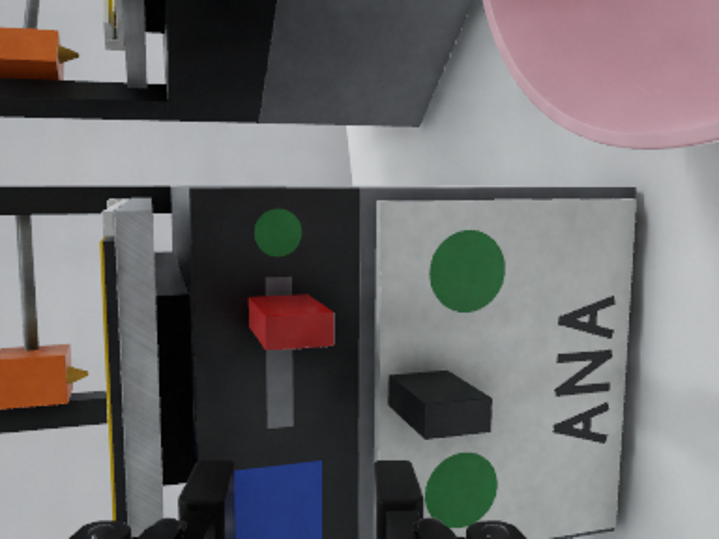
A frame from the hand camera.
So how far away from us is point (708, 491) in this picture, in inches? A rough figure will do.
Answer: 8 in
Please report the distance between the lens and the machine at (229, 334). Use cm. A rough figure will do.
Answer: 19 cm
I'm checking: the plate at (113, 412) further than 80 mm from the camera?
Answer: Yes
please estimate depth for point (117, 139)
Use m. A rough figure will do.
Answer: 0.51 m
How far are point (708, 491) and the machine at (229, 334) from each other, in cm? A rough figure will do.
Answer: 15 cm
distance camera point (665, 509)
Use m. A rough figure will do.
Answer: 0.22 m
